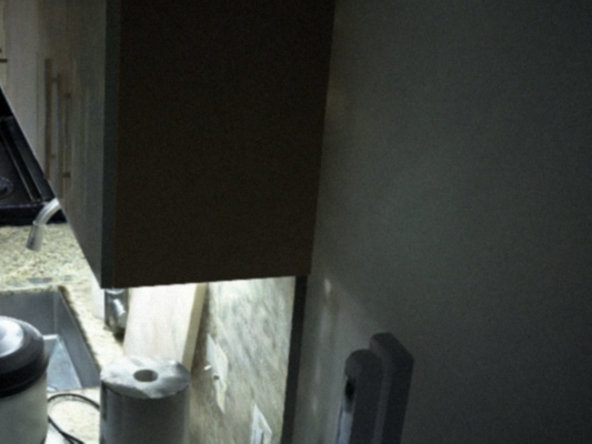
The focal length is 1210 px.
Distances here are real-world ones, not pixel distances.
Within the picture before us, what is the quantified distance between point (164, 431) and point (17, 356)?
0.365 metres

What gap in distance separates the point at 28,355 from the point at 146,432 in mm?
344

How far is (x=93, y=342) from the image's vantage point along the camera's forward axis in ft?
9.163

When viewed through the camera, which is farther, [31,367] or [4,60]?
[4,60]

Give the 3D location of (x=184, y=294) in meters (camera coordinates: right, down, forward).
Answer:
(-0.215, 0.140, 2.337)

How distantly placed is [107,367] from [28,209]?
4.528 ft

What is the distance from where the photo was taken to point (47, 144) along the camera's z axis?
195.7cm

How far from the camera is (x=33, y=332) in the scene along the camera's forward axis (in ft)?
7.641

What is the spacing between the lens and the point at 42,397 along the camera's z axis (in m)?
2.305

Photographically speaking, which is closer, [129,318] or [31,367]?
[31,367]

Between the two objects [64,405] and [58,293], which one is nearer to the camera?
[64,405]

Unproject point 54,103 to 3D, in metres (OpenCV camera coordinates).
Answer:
(-0.396, -0.194, 1.984)

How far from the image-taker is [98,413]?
2.511 metres

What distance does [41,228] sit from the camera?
2672mm

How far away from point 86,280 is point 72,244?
0.229 meters

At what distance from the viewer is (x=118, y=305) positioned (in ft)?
9.129

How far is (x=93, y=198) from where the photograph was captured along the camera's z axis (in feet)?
5.690
